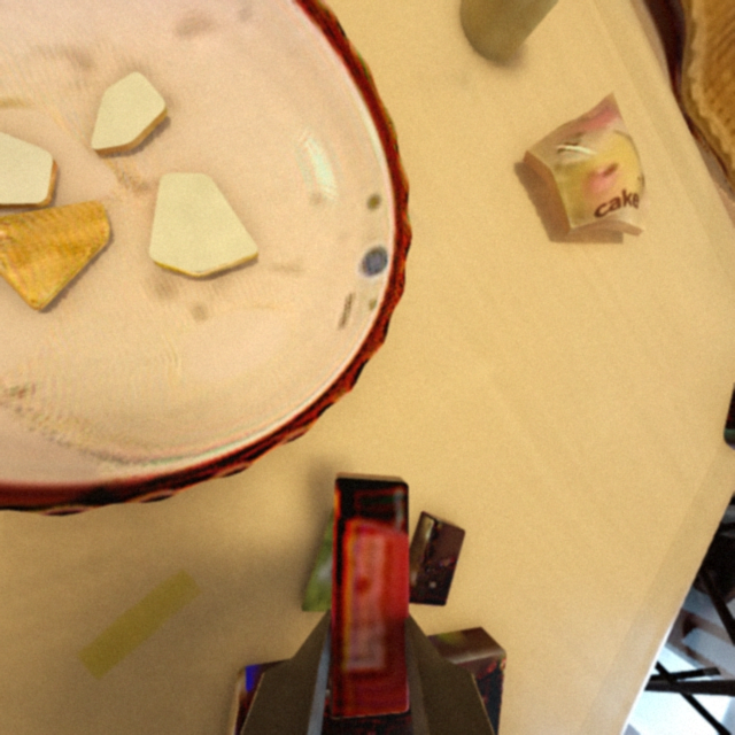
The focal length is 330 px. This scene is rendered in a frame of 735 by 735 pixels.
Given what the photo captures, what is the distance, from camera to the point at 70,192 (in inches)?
5.09

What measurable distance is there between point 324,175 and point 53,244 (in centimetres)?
11.4

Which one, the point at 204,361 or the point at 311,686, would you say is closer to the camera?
the point at 311,686

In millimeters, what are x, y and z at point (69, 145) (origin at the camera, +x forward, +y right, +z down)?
(130, -116, -87)

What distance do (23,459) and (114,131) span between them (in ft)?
0.41

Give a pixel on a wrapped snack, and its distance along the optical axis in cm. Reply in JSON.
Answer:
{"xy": [592, 149], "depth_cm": 21.2}

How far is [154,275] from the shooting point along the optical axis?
140 millimetres

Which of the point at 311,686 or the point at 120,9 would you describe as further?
the point at 120,9

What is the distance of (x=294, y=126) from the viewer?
0.16m

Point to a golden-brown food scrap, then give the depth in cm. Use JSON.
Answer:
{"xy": [45, 252], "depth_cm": 12.0}

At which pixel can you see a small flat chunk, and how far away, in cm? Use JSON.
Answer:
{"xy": [128, 100], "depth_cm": 13.2}

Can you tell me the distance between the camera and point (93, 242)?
127 millimetres

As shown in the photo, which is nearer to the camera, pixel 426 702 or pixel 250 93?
pixel 426 702

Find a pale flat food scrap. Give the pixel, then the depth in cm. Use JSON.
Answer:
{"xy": [219, 240], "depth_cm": 14.2}

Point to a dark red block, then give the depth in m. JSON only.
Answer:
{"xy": [368, 527], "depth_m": 0.101}

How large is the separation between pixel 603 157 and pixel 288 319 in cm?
22.3

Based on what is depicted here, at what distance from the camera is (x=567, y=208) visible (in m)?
0.23

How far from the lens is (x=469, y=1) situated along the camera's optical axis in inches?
8.47

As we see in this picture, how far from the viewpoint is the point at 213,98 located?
15.1 cm

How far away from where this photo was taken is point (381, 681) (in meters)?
0.10

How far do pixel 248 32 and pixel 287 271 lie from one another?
0.341 feet

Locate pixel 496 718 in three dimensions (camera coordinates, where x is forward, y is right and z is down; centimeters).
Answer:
(19.2, 7.5, 20.3)

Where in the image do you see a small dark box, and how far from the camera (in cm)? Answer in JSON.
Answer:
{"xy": [431, 530], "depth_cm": 18.9}
